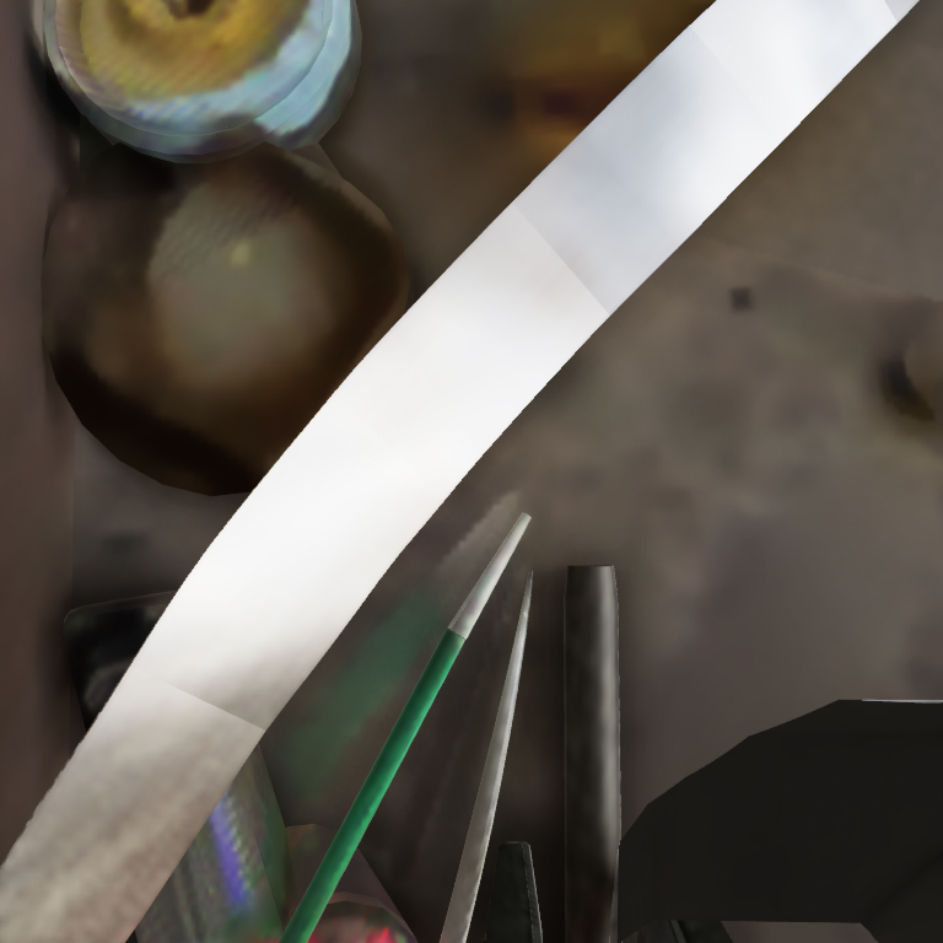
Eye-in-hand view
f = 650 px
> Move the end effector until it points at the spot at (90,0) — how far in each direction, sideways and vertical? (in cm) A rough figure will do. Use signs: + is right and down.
(-9, -12)
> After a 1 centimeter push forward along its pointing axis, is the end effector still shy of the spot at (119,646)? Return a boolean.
True
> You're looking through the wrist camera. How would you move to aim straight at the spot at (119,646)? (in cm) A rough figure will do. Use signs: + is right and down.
(-8, -2)
